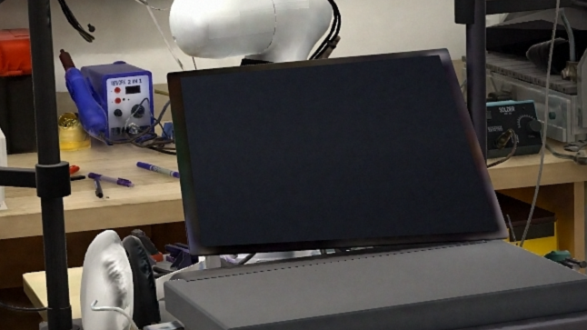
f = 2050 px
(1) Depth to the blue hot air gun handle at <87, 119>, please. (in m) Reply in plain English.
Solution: The blue hot air gun handle at <87, 119> has a depth from the camera of 3.77 m.
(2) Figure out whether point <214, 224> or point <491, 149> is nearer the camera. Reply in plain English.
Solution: Between point <491, 149> and point <214, 224>, the one more in the foreground is point <214, 224>.
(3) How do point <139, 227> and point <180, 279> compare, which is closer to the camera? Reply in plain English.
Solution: Between point <139, 227> and point <180, 279>, the one more in the foreground is point <180, 279>.
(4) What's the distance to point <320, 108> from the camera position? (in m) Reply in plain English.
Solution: Point <320, 108> lies at roughly 2.58 m from the camera.
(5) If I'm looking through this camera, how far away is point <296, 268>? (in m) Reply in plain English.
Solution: From the viewpoint of this photo, point <296, 268> is 2.47 m away.
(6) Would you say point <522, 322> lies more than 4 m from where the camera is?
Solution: No
